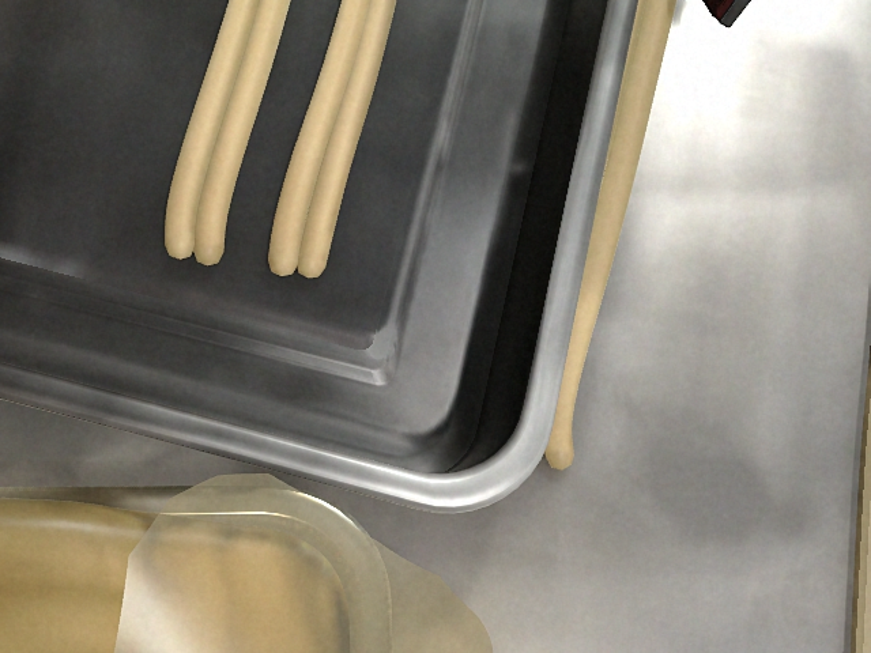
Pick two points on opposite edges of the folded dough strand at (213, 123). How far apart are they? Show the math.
True size ~ 2.2 cm
Edges: (190, 117), (250, 133)
Size in the image = sqrt((250 - 190)**2 + (133 - 117)**2) = 62 px
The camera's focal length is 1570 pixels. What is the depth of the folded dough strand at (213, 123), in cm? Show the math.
Distance from the camera = focal length * true size / size in the image = 1570 * 2.2 / 62 = 55.7 cm
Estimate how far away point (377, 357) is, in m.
0.550
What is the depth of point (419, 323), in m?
0.559
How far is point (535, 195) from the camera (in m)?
0.567
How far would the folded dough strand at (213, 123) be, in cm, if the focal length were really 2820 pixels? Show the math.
Distance from the camera = focal length * true size / size in the image = 2820 * 2.2 / 62 = 100.1 cm
